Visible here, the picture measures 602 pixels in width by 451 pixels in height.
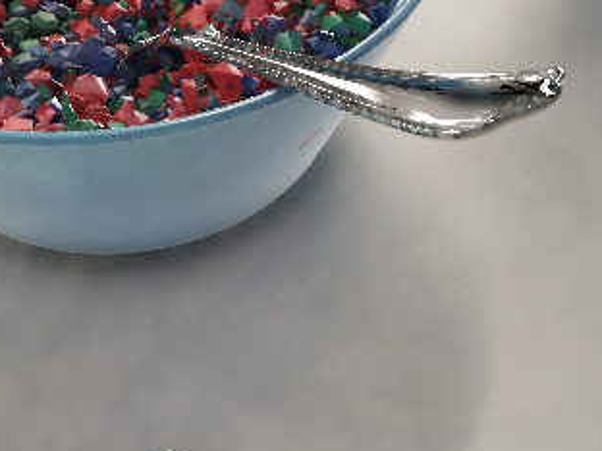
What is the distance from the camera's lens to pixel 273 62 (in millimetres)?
267

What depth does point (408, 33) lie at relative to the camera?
0.385 m

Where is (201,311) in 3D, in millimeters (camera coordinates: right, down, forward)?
(-24, 21, 308)

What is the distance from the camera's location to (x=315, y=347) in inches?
11.81

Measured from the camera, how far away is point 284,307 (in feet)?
1.013

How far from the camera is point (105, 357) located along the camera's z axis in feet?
0.977

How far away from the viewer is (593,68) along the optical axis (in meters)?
0.372

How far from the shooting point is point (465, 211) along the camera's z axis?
331 millimetres

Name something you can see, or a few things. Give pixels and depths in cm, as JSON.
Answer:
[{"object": "spoon", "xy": [398, 91], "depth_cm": 23.6}]

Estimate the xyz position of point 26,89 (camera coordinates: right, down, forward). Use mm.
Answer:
(-67, -33, 301)

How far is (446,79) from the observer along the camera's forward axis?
0.775 ft

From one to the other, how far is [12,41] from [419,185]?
11.6cm

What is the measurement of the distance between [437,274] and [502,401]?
40mm
